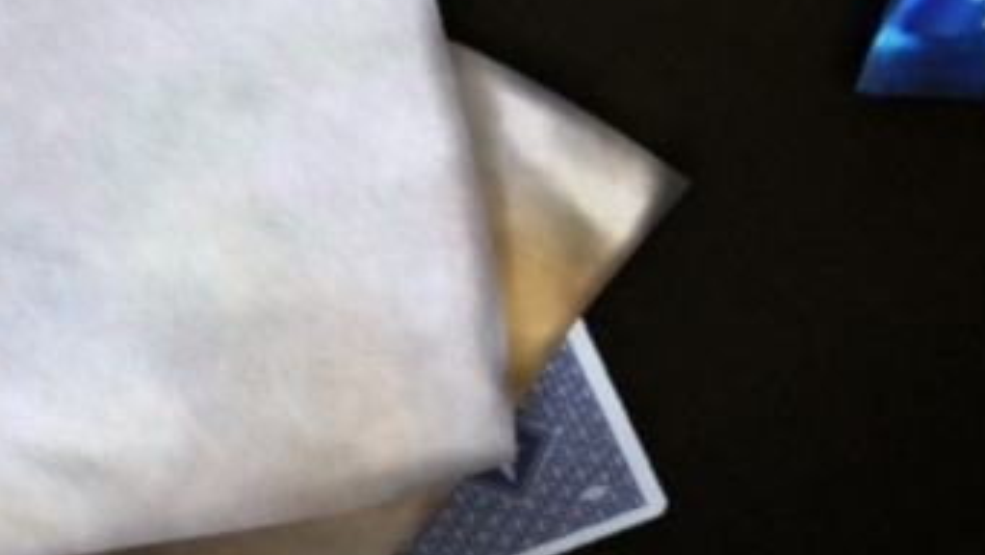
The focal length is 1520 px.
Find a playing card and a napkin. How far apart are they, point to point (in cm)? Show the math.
Playing card: at (506, 510), depth ≈ 34.8 cm
Napkin: at (599, 198), depth ≈ 30.5 cm
Gap across the image ≈ 6.6 cm
Depth gap = 34.8 − 30.5 = 4.3 cm
Total distance = √(gap across the image² + depth gap²) = √(6.6² + 4.3²) = 7.9 cm
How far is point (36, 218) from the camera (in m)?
0.305
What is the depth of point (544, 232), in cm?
30.9
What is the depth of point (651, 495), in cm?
34.6
